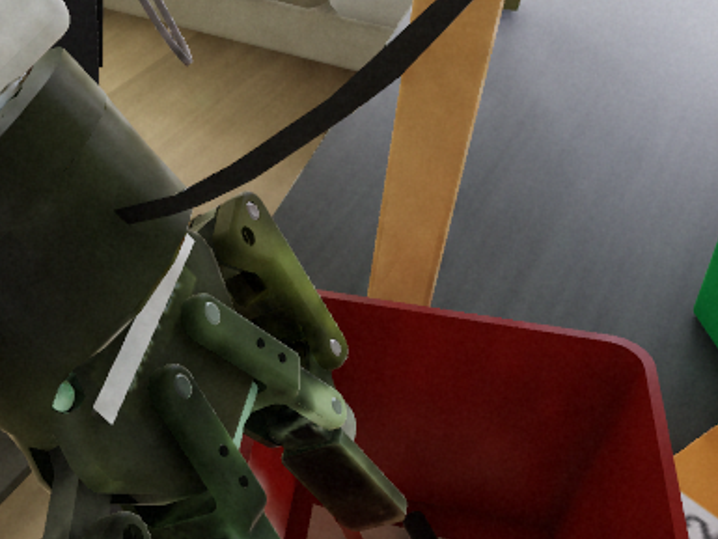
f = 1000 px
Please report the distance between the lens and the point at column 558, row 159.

68.8 cm.

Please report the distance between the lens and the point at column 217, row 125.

157.3 cm.

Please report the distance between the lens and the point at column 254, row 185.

143.8 cm.

